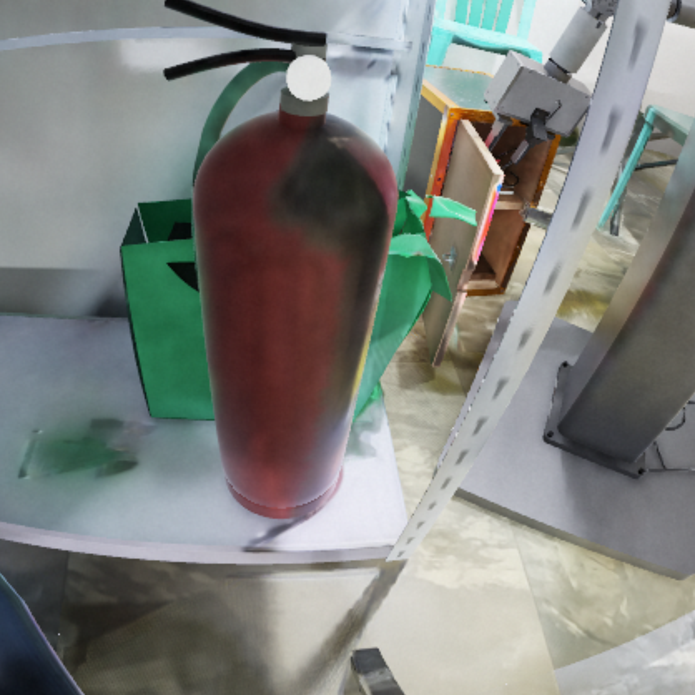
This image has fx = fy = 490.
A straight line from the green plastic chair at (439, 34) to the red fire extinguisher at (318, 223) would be 1446 mm long.
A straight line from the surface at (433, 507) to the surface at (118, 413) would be 460 mm long.
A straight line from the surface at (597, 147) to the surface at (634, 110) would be 29 mm long.
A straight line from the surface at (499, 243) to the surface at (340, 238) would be 806 mm long.
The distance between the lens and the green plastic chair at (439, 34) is 1344 mm.
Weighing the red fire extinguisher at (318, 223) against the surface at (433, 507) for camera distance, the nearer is the red fire extinguisher at (318, 223).
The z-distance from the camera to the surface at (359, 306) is 367 mm.
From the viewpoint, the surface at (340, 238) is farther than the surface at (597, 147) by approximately 89 mm.
